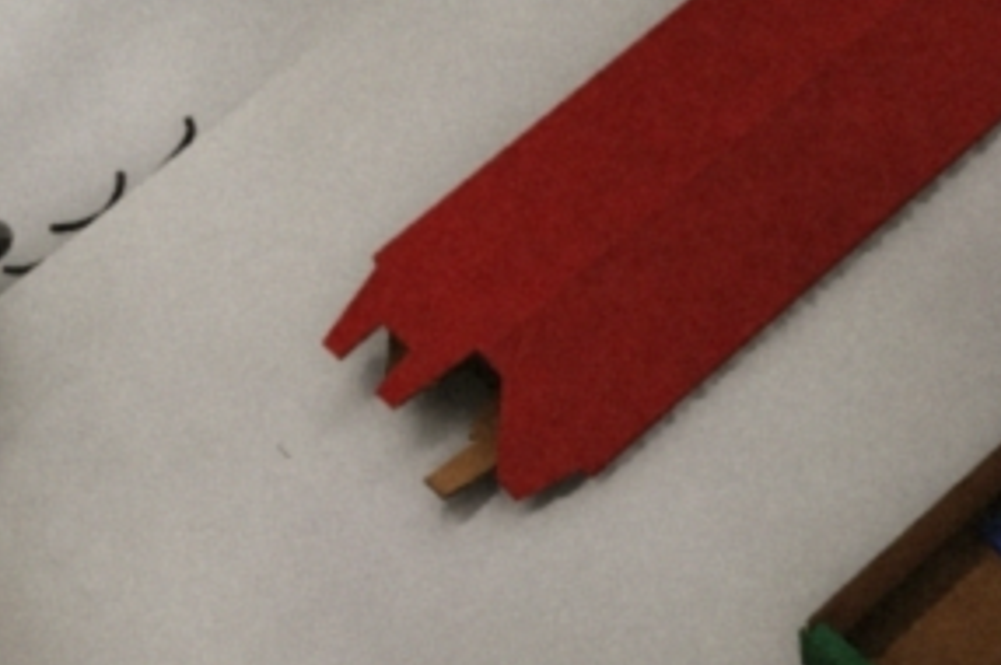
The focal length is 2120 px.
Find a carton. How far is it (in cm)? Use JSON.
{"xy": [873, 99], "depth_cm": 86.6}
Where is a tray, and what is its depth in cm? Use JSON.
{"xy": [971, 628], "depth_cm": 75.9}
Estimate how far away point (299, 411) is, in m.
0.86
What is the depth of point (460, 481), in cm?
81.5
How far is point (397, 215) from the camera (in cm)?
90.2
